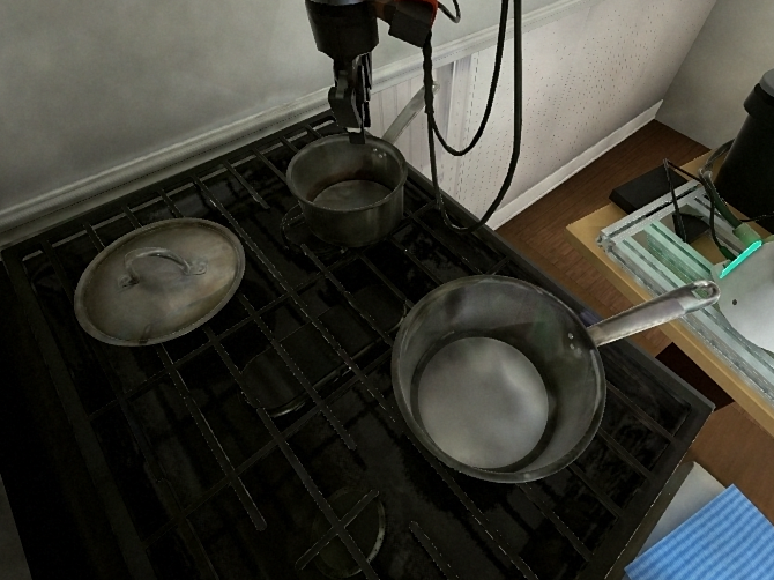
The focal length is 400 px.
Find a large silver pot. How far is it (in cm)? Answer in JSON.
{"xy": [528, 354], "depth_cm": 47.1}
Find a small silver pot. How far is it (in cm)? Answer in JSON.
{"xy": [351, 215], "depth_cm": 49.5}
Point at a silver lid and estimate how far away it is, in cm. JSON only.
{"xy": [138, 305], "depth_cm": 47.8}
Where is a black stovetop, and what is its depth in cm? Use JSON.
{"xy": [92, 448], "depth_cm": 39.3}
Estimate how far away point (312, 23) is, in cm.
43.3
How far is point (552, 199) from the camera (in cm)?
200.4
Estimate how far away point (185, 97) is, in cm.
64.4
